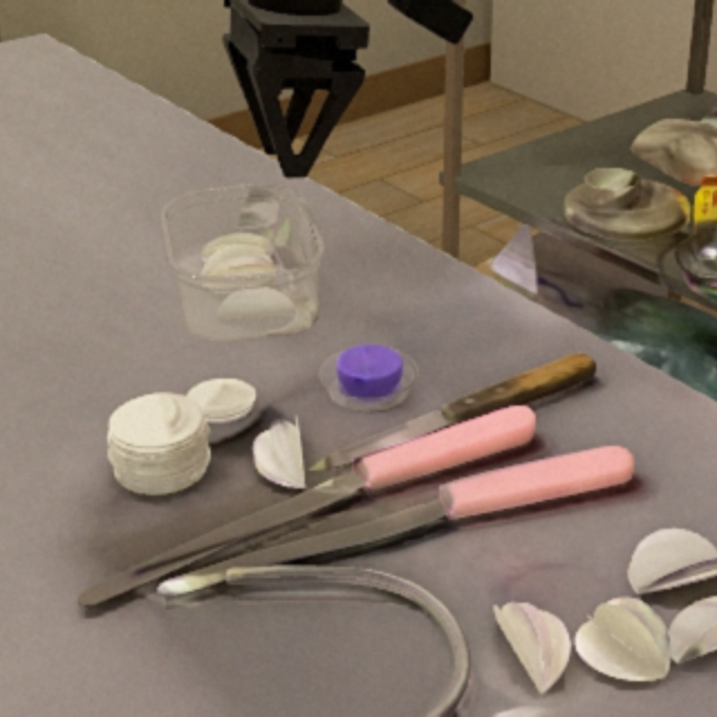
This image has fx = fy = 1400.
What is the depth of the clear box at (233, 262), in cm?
88.8
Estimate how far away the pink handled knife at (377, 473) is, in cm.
77.5
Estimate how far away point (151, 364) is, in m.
0.873
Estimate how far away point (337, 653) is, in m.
0.655
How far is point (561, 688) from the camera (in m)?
0.638
